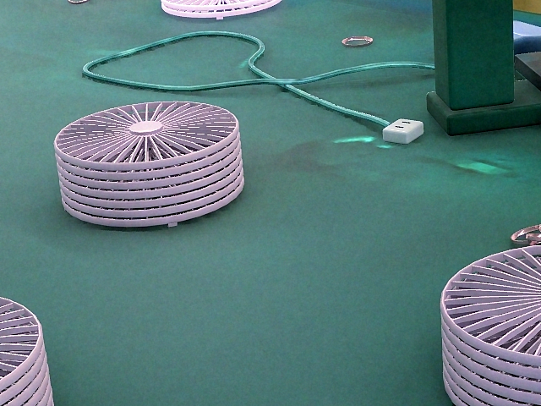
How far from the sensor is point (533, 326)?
0.749 m

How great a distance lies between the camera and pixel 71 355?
859 mm

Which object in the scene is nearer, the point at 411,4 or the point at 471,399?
the point at 471,399

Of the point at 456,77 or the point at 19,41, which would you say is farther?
the point at 19,41

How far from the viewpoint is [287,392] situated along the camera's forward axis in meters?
0.796

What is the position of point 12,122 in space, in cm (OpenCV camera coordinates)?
(-23.7, -7.4, 129.4)

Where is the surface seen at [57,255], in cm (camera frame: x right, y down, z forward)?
(-15.1, 3.7, 100.3)

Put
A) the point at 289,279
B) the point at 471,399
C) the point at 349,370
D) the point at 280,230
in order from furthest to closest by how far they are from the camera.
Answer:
the point at 280,230, the point at 289,279, the point at 349,370, the point at 471,399

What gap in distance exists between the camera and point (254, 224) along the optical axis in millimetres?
1025

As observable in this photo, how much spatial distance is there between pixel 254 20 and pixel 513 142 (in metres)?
0.495

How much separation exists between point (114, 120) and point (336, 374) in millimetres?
368

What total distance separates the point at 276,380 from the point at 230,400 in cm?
3.3

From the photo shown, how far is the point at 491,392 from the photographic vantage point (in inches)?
28.63

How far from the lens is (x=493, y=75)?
3.792ft

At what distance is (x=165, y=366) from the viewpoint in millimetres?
837

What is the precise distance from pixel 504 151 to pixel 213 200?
0.244m

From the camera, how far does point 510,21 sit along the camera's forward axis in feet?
3.745
